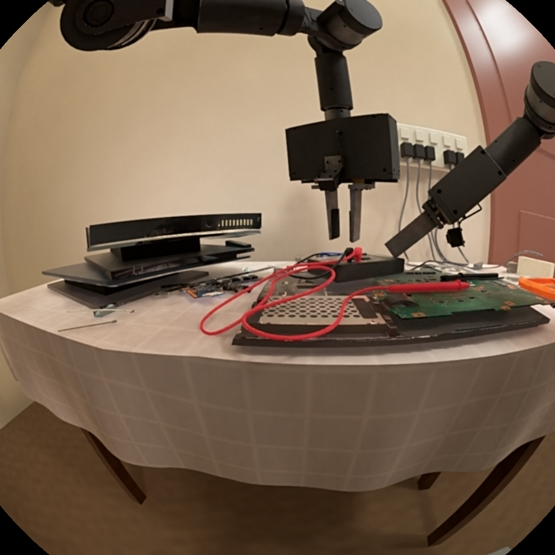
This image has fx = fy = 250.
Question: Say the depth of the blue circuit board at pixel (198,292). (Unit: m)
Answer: Roughly 0.292 m

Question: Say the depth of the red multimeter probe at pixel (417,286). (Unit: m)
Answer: Roughly 0.215 m

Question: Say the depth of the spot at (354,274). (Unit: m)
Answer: Roughly 0.277 m

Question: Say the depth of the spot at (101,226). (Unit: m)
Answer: Roughly 0.210 m

